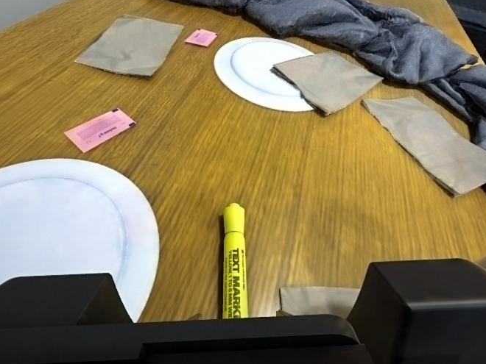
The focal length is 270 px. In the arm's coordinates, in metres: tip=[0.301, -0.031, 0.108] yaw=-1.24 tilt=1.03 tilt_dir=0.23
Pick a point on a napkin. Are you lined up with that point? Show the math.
Napkin: pixel (140, 38)
Where the gripper would land if lowered straight down: (229, 329)
Offset right in the image ≈ -0.122 m
Offset up in the image ≈ 0.376 m
Image right, in the arm's axes = (cos(yaw), sin(yaw)) = (cos(-1.24), sin(-1.24)) = (0.325, -0.946)
Image up, in the arm's axes = (-sin(yaw), cos(yaw)) = (0.946, 0.325)
Move = offset right × image right + offset up × image up = -0.122 × (0.325, -0.946) + 0.376 × (0.946, 0.325) = (0.316, 0.238) m
Goal = tip + move = (0.301, -0.031) + (0.316, 0.238) = (0.617, 0.207) m
Distance to move = √(0.316² + 0.238²) = 0.396 m
Lined up (within 0.02 m)? 0.396 ≥ 0.02, so no
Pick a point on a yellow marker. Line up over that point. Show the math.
Yellow marker: pixel (236, 293)
Where the gripper would land if lowered straight down: (229, 329)
Offset right in the image ≈ 0.005 m
Offset up in the image ≈ 0.021 m
Image right, in the arm's axes = (cos(yaw), sin(yaw)) = (cos(-1.24), sin(-1.24)) = (0.325, -0.946)
Image up, in the arm's axes = (-sin(yaw), cos(yaw)) = (0.946, 0.325)
Move = offset right × image right + offset up × image up = 0.005 × (0.325, -0.946) + 0.021 × (0.946, 0.325) = (0.021, 0.002) m
Goal = tip + move = (0.301, -0.031) + (0.021, 0.002) = (0.322, -0.029) m
Distance to move = √(0.021² + 0.002²) = 0.021 m
Already lined up (within 0.02 m)? 0.021 ≥ 0.02, so no
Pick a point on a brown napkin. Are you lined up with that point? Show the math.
Brown napkin: pixel (330, 88)
Where the gripper would land if lowered straight down: (229, 329)
Offset right in the image ≈ 0.155 m
Offset up in the image ≈ 0.288 m
Image right, in the arm's axes = (cos(yaw), sin(yaw)) = (cos(-1.24), sin(-1.24)) = (0.325, -0.946)
Image up, in the arm's axes = (-sin(yaw), cos(yaw)) = (0.946, 0.325)
Move = offset right × image right + offset up × image up = 0.155 × (0.325, -0.946) + 0.288 × (0.946, 0.325) = (0.323, -0.053) m
Goal = tip + move = (0.301, -0.031) + (0.323, -0.053) = (0.624, -0.084) m
Distance to move = √(0.323² + (-0.053)²) = 0.327 m
Lined up (within 0.02 m)? 0.327 ≥ 0.02, so no
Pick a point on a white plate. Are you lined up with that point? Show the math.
White plate: pixel (249, 61)
Where the gripper would land if lowered straight down: (229, 329)
Offset right in the image ≈ 0.039 m
Offset up in the image ≈ 0.329 m
Image right, in the arm's axes = (cos(yaw), sin(yaw)) = (cos(-1.24), sin(-1.24)) = (0.325, -0.946)
Image up, in the arm's axes = (-sin(yaw), cos(yaw)) = (0.946, 0.325)
Move = offset right × image right + offset up × image up = 0.039 × (0.325, -0.946) + 0.329 × (0.946, 0.325) = (0.324, 0.070) m
Goal = tip + move = (0.301, -0.031) + (0.324, 0.070) = (0.625, 0.039) m
Distance to move = √(0.324² + 0.070²) = 0.331 m
Lined up (within 0.02 m)? 0.331 ≥ 0.02, so no
